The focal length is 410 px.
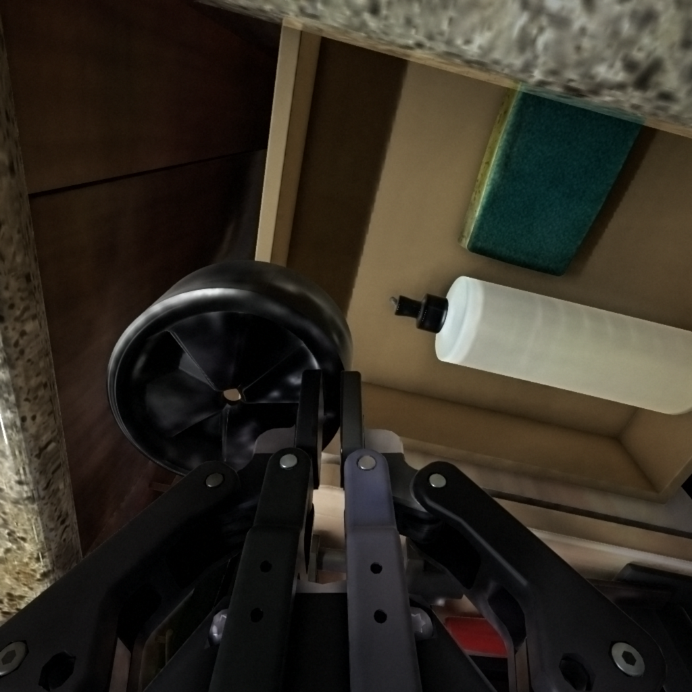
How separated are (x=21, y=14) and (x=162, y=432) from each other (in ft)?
0.771

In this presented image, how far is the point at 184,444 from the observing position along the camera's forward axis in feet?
0.551

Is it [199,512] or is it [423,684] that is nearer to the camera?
[423,684]

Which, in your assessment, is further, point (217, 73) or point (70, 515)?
point (217, 73)

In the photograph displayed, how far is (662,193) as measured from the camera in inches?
10.75

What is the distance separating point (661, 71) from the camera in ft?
0.448

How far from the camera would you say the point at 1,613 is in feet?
1.098

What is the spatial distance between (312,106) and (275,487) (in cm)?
24.8

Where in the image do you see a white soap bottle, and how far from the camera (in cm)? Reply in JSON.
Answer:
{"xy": [592, 359], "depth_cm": 26.8}

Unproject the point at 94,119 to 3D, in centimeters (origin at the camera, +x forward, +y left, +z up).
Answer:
(28.7, 17.5, 15.8)

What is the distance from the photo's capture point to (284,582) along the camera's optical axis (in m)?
0.082

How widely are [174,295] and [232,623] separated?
9.7 cm

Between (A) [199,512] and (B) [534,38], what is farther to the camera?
(B) [534,38]

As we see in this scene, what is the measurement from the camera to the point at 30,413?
24.1 centimetres

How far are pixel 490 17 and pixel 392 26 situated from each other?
32mm

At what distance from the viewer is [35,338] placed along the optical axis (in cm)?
23.1

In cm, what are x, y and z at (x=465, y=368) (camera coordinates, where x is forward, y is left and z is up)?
(34.7, -10.1, -1.9)

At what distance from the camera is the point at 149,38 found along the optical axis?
12.91 inches
